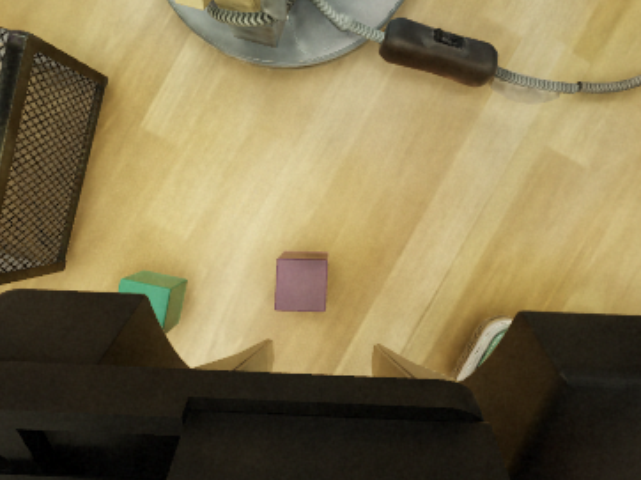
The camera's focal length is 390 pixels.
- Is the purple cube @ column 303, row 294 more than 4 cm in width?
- nope
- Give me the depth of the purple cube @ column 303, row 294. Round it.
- 19 cm
